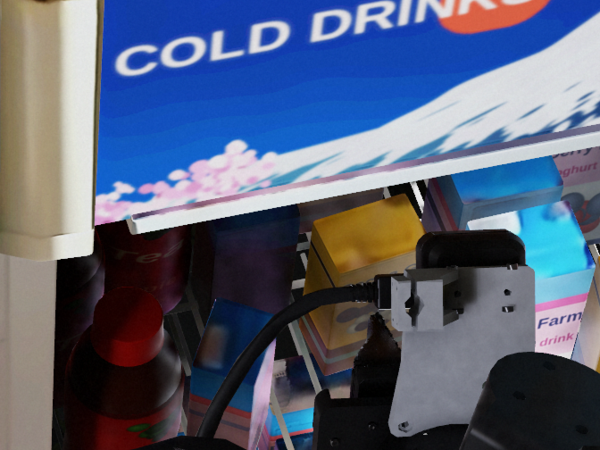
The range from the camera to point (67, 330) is 4.6 feet.
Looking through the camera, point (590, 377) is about 4.0 feet away.
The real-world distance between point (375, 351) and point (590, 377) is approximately 0.4 feet.
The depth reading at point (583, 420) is 3.9 feet.
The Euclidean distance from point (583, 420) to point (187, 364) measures 1.7 feet.
